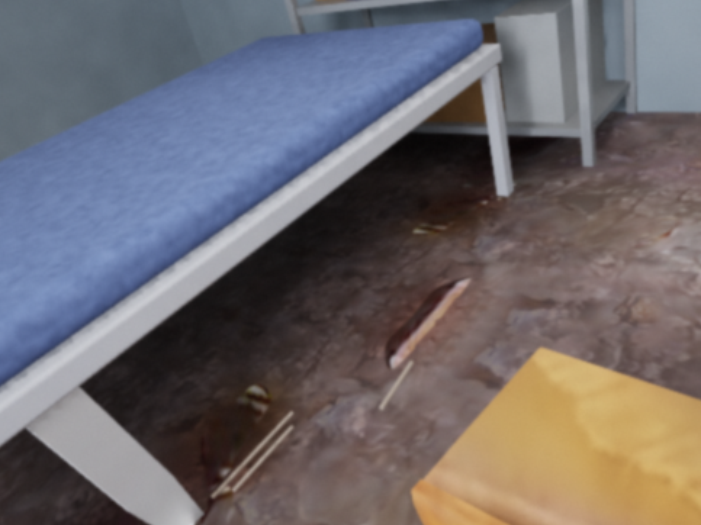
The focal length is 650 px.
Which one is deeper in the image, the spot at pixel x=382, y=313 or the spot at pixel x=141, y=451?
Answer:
the spot at pixel x=382, y=313
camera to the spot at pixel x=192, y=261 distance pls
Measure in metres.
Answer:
1.03 meters
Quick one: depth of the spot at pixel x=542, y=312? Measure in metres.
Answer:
1.37 meters
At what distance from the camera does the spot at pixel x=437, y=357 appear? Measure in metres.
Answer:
1.33 meters
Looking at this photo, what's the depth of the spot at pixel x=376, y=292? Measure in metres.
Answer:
1.60 meters
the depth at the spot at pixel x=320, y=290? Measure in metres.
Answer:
1.67 meters
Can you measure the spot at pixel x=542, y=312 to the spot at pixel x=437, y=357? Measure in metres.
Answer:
0.25 meters
